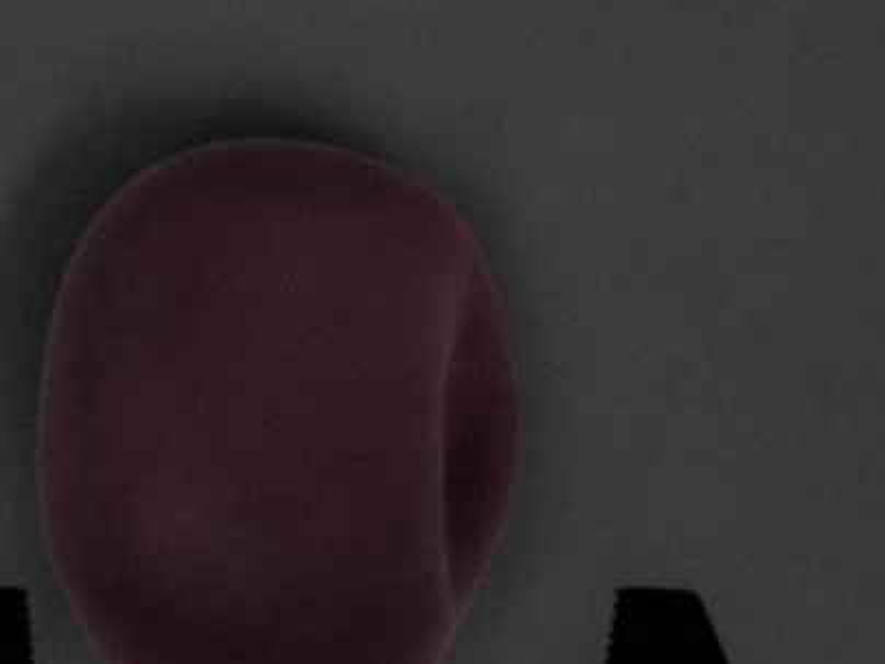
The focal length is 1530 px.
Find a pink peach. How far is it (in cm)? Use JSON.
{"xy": [196, 336], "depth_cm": 16.1}
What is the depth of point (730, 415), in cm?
21.2
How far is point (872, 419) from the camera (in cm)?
21.4
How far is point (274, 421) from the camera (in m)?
0.158
